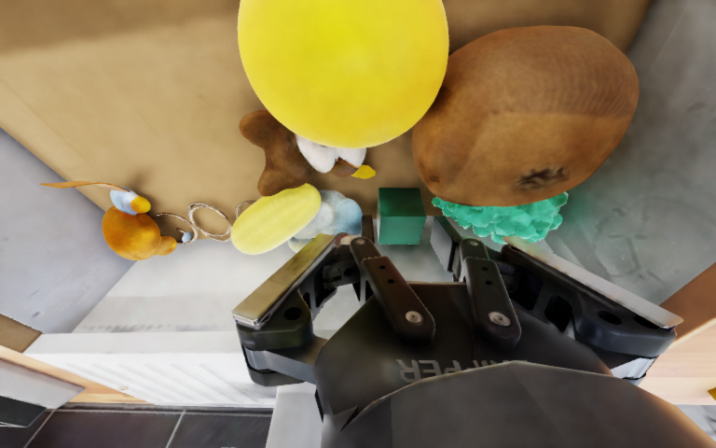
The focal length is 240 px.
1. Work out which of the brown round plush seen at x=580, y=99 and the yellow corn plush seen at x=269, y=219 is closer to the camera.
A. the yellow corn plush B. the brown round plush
B
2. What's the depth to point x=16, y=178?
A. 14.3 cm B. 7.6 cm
A
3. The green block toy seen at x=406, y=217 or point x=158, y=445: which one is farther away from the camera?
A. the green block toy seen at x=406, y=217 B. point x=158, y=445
B
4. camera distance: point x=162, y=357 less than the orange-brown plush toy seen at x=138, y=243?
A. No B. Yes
B
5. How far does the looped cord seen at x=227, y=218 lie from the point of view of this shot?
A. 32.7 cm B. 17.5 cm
B
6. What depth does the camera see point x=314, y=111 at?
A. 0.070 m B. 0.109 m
A
